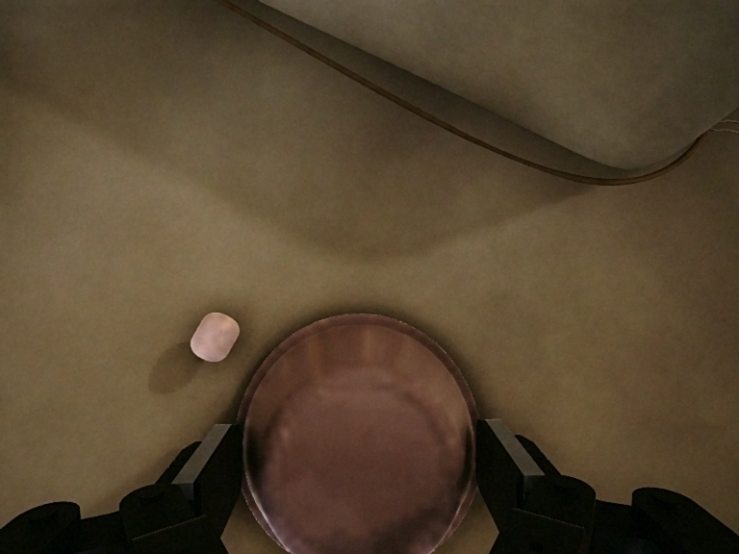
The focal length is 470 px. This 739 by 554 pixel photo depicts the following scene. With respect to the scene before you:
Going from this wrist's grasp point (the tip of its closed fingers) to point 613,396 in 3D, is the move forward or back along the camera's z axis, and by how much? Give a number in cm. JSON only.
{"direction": "forward", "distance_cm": 1.9}

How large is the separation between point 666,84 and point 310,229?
0.387ft

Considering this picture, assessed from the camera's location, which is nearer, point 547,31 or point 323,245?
point 547,31

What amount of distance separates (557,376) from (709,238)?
7.7 centimetres

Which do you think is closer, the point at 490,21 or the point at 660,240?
the point at 490,21

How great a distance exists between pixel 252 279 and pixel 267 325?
0.66 inches

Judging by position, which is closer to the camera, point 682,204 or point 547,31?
point 547,31

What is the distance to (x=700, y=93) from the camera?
0.136 meters

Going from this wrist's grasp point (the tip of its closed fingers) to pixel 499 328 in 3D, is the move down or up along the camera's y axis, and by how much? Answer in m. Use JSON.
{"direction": "up", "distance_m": 0.036}

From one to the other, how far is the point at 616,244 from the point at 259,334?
0.132 metres

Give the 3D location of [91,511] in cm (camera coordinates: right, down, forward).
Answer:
(-9.3, 7.9, 15.7)

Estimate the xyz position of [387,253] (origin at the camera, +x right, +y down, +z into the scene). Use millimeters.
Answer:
(6, -8, 165)

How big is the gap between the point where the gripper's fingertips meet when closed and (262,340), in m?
0.049

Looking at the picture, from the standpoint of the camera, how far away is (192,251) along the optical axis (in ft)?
0.534

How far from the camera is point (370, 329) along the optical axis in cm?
15.1

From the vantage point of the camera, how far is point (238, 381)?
0.161 meters

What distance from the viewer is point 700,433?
167 millimetres

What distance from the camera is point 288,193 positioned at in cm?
16.6

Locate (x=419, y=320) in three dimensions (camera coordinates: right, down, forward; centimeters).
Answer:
(1.7, 1.5, 16.4)

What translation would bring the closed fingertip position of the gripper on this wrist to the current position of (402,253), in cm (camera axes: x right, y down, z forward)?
(1.5, -6.2, 2.0)

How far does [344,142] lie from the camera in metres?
0.168

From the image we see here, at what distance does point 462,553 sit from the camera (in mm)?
159

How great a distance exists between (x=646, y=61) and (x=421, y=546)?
0.147 m

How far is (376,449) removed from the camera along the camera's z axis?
4.75 inches

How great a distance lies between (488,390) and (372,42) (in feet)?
0.426
